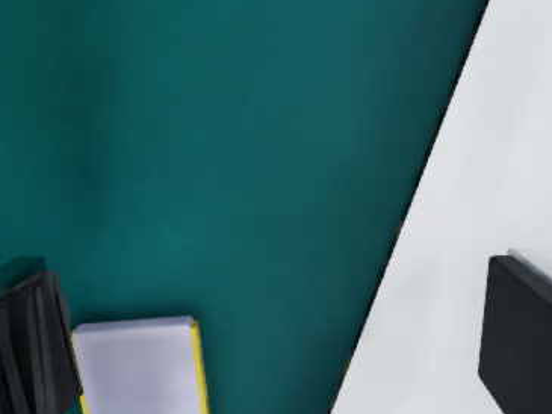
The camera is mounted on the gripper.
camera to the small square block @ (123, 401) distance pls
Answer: 0.11 meters
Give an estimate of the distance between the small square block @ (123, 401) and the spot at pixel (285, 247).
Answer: 0.04 meters
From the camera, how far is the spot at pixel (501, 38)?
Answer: 0.10 meters
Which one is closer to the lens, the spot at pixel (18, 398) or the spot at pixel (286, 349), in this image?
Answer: the spot at pixel (18, 398)
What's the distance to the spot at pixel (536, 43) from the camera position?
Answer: 0.10 meters
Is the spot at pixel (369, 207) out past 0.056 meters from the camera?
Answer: yes
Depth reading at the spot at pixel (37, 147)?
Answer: 0.11 meters
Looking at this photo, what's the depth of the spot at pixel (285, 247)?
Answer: 0.11 meters
